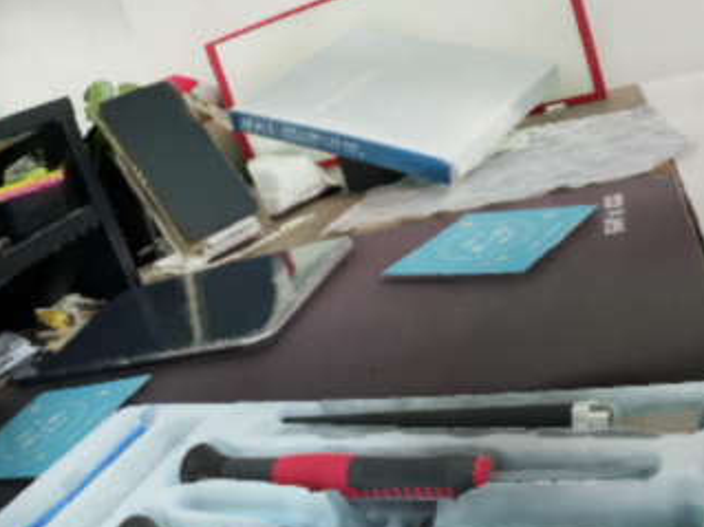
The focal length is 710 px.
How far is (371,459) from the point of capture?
0.180 m

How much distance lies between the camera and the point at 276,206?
638 millimetres

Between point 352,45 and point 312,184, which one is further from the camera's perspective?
point 352,45

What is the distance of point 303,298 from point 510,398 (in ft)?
0.667

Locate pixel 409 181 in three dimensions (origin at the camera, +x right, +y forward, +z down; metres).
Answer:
(0.047, 0.592, -0.068)

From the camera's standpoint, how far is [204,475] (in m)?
0.206

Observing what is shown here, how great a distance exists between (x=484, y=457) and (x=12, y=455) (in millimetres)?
248

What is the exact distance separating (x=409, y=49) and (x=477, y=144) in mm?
187

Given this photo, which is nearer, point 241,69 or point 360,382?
point 360,382

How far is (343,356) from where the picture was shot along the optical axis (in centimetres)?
29.7

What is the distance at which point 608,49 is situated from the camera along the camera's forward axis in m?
0.756

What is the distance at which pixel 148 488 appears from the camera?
0.669 ft

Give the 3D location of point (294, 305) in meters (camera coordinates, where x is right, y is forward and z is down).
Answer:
(-0.030, 0.368, 0.022)

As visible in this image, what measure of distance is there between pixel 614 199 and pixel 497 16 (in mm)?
406

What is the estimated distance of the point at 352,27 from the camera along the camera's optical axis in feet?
2.510

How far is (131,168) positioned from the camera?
0.548 m
